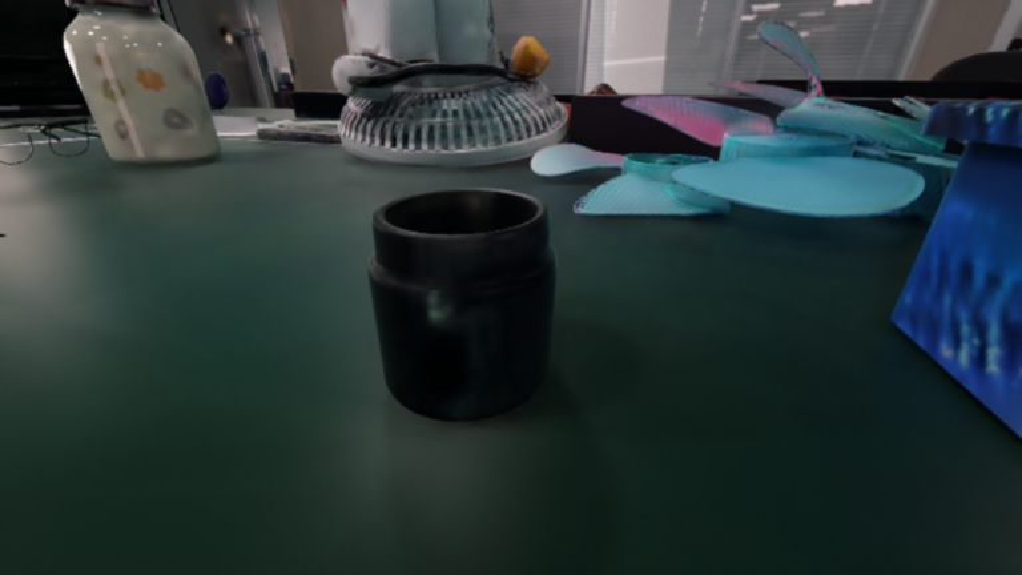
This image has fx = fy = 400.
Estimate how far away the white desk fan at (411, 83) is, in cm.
34.4
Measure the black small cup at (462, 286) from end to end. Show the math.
Physical size ~ 5.0 cm
Edge pixels: (462, 188), (462, 421)
Size in pixels = 421 - 188 = 233 px
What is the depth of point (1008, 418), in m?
0.074
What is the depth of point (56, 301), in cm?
11.8
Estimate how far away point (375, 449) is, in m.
0.071
